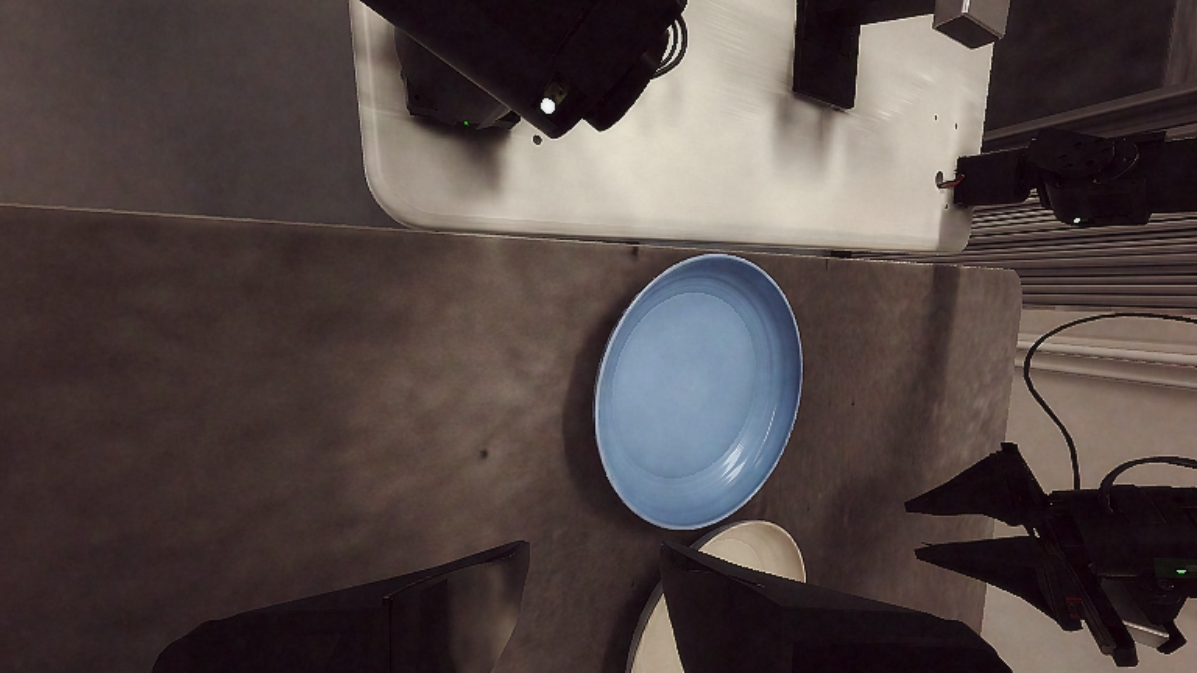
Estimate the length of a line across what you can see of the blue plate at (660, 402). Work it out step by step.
True size ≈ 19.9 cm
Edges: (653, 524), (741, 258)
Size in the image = √((741 - 653)² + (524 - 258)²) = 280 px
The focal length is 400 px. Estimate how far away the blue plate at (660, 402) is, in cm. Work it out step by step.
Depth = focal length × true size / size in the image = 400 × 19.9 / 280 = 28.4 cm
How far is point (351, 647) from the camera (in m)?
0.054
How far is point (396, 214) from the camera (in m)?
0.203
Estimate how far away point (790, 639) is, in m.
0.056
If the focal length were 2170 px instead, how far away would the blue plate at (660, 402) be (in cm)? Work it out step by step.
Depth = focal length × true size / size in the image = 2170 × 19.9 / 280 = 154.2 cm
